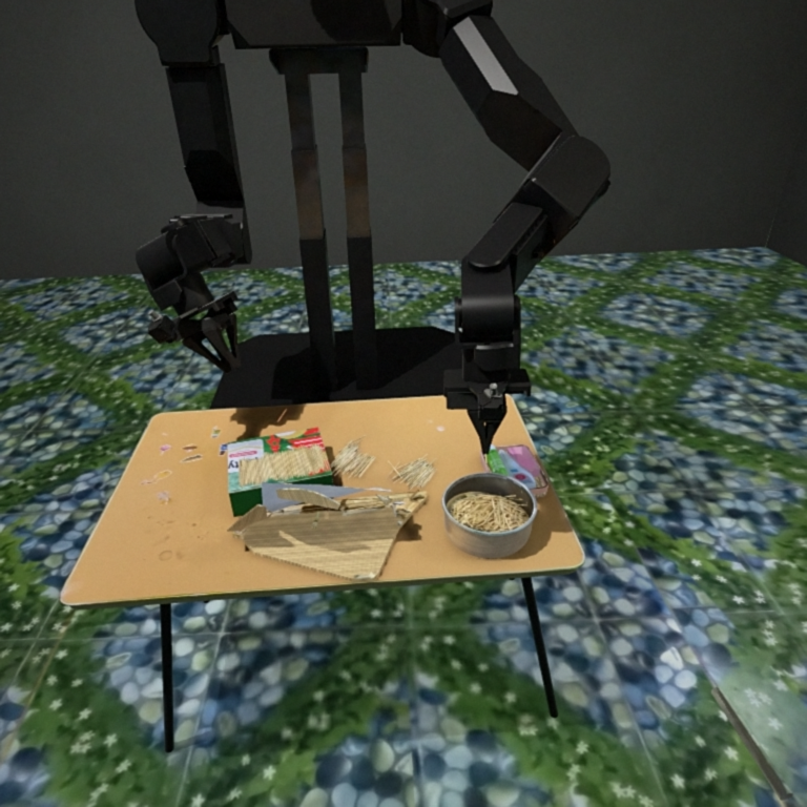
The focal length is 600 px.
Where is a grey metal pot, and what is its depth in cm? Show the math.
Position in the image: (473, 481)
Opposite edges: (444, 515), (535, 515)
Size in pixels = 535 - 444 = 91 px
Actual size ~ 10.9 cm
Depth = focal length * actual size / size in pixels = 600 * 10.9 / 91 = 71.9 cm
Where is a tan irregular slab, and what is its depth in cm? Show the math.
Position in the image: (309, 532)
Opposite edges: (230, 527), (396, 535)
Size in pixels = sqrt((396 - 230)**2 + (535 - 527)**2) = 166 px
Actual size ~ 20.2 cm
Depth = focal length * actual size / size in pixels = 600 * 20.2 / 166 = 73.0 cm
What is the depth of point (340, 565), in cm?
71.2
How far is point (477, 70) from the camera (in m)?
0.877
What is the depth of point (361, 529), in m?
0.766
